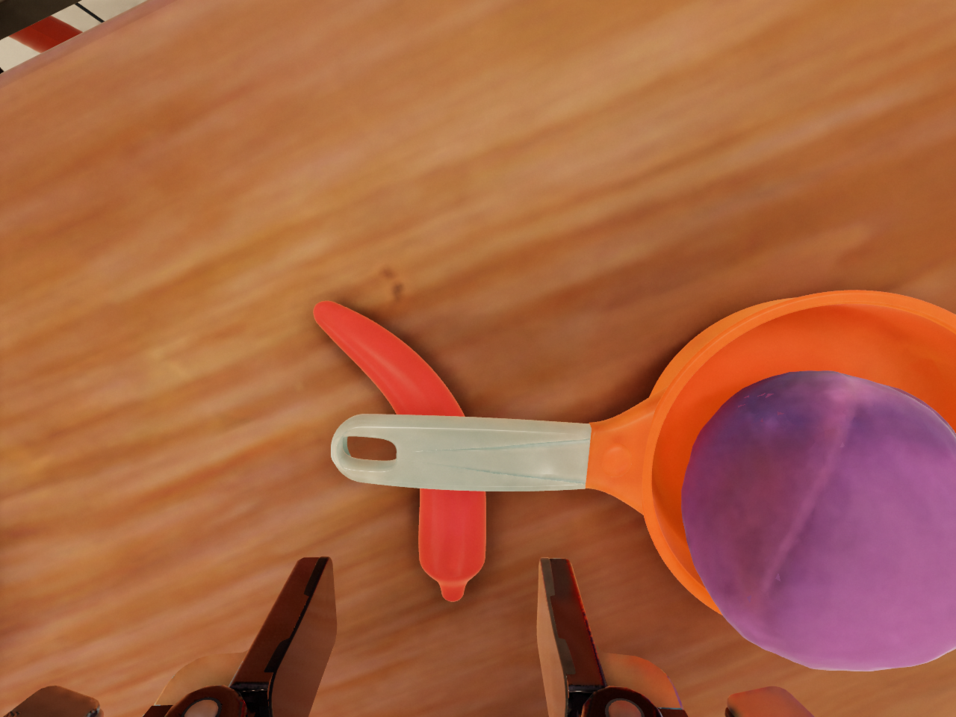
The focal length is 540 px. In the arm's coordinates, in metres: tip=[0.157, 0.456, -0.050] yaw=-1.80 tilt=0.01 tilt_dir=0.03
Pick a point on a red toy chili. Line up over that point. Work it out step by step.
Red toy chili: at (418, 388)
Going straight down, the gripper lands at: (442, 537)
Error right in the image ≈ -0.005 m
Error up in the image ≈ 0.041 m
Image right, in the arm's axes = (cos(yaw), sin(yaw)) = (cos(-1.80), sin(-1.80)) = (-0.227, -0.974)
Image up, in the arm's axes = (-sin(yaw), cos(yaw)) = (0.974, -0.227)
Move = error right * image right + error up * image up = -0.005 * (-0.227, -0.974) + 0.041 * (0.974, -0.227) = (0.041, -0.004) m
New position = tip + move = (0.157, 0.456) + (0.041, -0.004) = (0.198, 0.452) m
Length of the move = sqrt(0.041^2 + (-0.004)^2) = 0.041 m
Lined up to begin with (within 0.02 m)? 0.041 >= 0.02, so no
